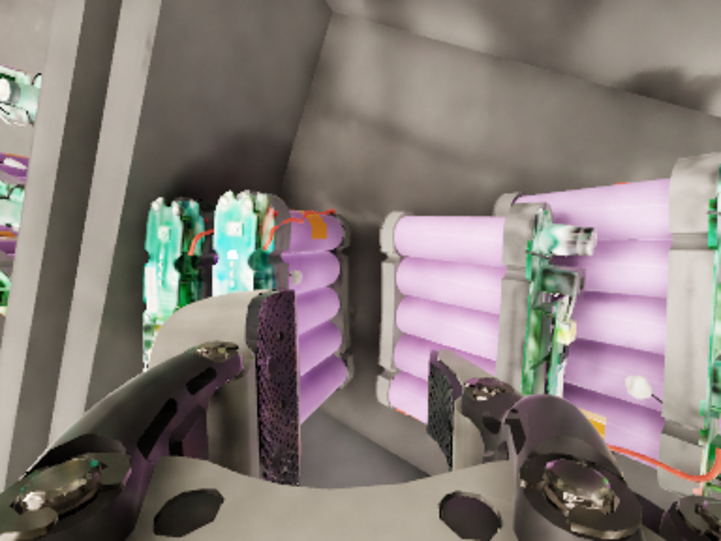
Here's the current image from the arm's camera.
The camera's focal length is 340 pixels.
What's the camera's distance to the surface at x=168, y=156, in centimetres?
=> 15.6 centimetres or so.
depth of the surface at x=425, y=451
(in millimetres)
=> Its depth is about 213 millimetres.
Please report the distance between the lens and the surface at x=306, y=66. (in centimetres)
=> Close to 20.9 centimetres.
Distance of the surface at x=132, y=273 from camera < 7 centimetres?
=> nope
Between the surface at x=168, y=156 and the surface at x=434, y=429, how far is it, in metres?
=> roughly 0.153 metres
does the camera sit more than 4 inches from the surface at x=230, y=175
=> yep
